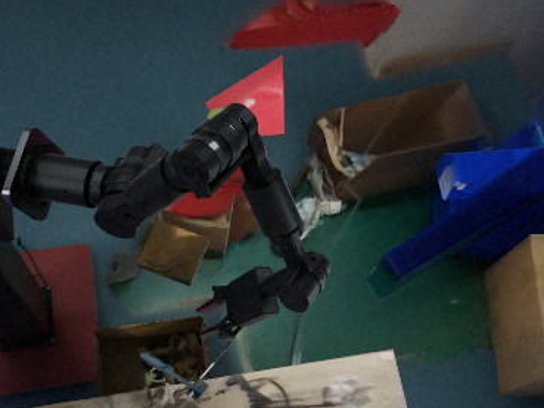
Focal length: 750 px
<question>Compute the depth of the surface at (432,248) in camera coordinates. In meters, please.</question>
<answer>about 2.44 meters</answer>
<question>Compute the depth of the surface at (201,212) in camera coordinates. In meters, please.</question>
<answer>about 2.17 meters</answer>
<question>Compute the depth of the flat carton near (168,246) in camera coordinates. In meters, please.</question>
<answer>about 2.13 meters</answer>
<question>Compute the depth of the surface at (204,357) in camera coordinates. In meters, please.</question>
<answer>about 2.44 meters</answer>
<question>Compute the depth of the surface at (434,258) in camera coordinates. In meters, please.</question>
<answer>about 2.48 meters</answer>
<question>Compute the depth of the surface at (28,295) in camera coordinates. In meters, please.</question>
<answer>about 2.15 meters</answer>
<question>What's the depth of the surface at (21,161) in this frame (meters)?</question>
<answer>about 1.42 meters</answer>
